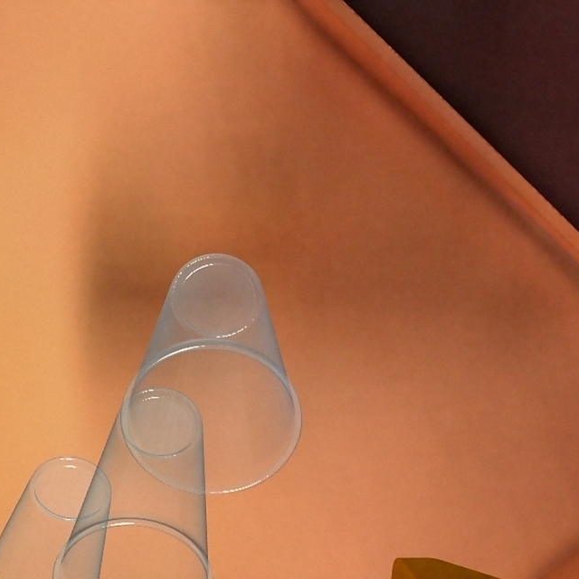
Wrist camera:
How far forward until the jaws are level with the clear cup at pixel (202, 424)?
4.9 centimeters

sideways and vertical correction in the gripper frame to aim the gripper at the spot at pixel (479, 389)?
right 7.4 centimeters, down 1.7 centimeters

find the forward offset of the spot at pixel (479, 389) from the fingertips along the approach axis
8.3 centimeters

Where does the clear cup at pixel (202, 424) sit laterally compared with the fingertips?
right 0.1 centimeters

